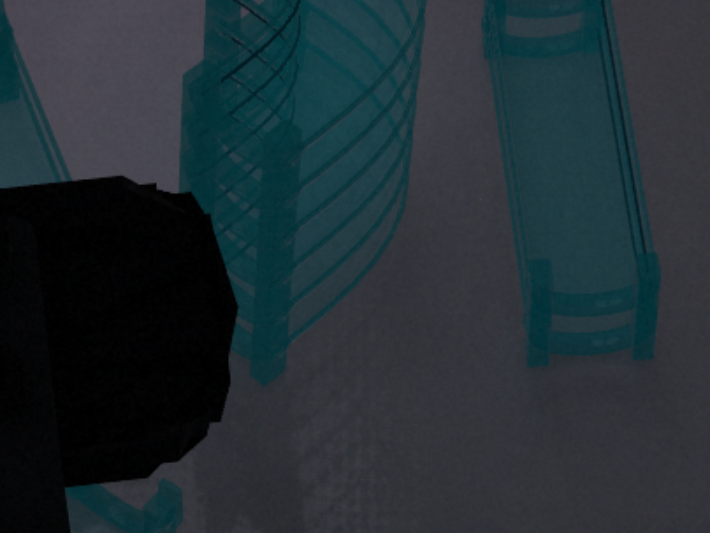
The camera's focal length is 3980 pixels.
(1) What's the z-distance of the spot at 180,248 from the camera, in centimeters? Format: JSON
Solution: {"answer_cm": 47.4}
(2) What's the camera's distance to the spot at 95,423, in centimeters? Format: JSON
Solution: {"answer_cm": 46.9}
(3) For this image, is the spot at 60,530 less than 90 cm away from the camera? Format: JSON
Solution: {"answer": true}
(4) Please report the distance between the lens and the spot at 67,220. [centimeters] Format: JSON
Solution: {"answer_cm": 47.3}
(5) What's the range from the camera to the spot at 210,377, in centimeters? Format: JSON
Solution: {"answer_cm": 47.3}
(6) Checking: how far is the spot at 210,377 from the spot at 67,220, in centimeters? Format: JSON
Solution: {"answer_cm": 2.5}
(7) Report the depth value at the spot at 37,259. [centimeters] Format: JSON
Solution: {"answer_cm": 46.9}
